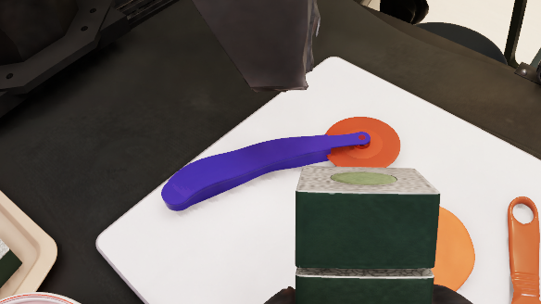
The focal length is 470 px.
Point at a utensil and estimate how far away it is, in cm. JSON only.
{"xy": [192, 181], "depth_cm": 32.3}
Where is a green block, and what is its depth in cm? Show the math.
Position in the image: (392, 209)
Edge pixels: (295, 216), (438, 220)
Size in the image = sqrt((438 - 295)^2 + (220 - 216)^2) = 143 px
Actual size: about 3.6 cm
Depth = focal length * actual size / size in the image = 470 * 3.6 / 143 = 11.8 cm
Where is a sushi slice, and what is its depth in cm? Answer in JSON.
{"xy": [3, 264], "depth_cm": 25.9}
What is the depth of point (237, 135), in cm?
37.4
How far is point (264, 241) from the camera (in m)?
0.305
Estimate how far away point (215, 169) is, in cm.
33.0
